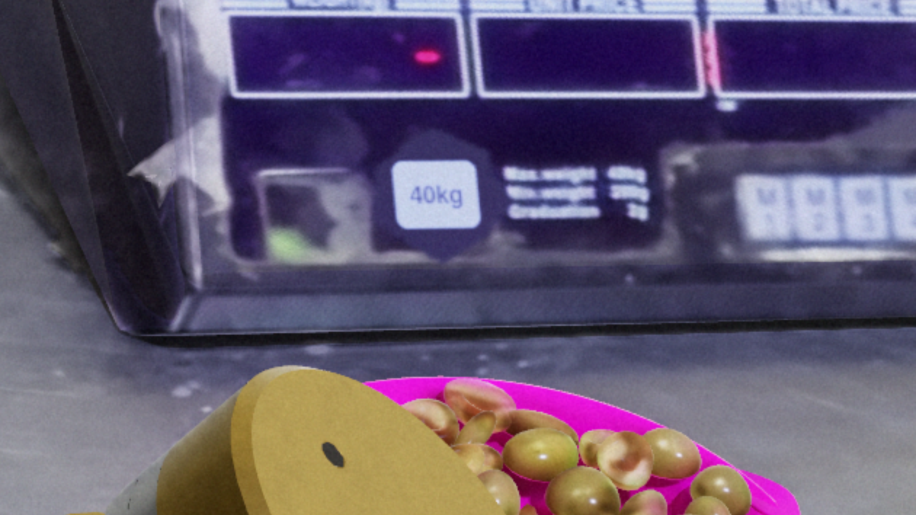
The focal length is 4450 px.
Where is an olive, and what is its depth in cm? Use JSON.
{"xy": [593, 499], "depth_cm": 122.2}
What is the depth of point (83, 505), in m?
1.196
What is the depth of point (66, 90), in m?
1.329
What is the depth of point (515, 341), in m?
1.321
